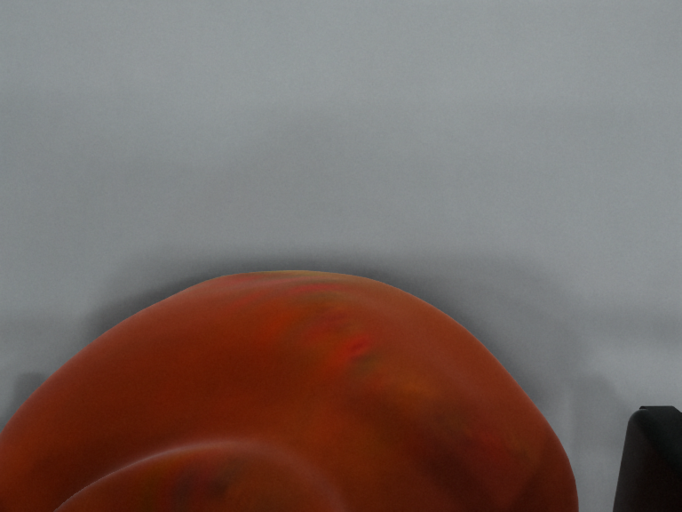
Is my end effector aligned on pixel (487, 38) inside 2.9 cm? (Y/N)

N

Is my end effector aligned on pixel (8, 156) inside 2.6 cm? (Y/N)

N

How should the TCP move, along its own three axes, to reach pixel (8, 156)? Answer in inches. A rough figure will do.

2 to the left, 1 up, 3 forward

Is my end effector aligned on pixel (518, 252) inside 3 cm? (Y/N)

N

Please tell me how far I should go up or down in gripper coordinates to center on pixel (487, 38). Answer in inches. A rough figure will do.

2 up

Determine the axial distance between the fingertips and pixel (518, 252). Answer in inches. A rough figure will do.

2

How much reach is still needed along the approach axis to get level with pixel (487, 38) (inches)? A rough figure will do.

3

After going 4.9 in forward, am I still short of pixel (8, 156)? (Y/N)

N

